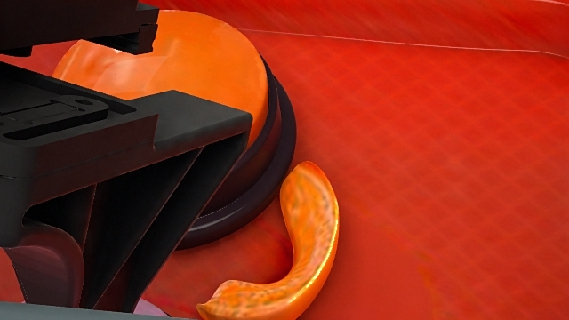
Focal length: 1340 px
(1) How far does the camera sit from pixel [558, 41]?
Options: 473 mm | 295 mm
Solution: 473 mm
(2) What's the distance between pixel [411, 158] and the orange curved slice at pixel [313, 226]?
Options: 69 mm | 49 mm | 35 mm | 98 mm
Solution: 49 mm
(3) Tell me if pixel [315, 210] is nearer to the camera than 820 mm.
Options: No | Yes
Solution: Yes
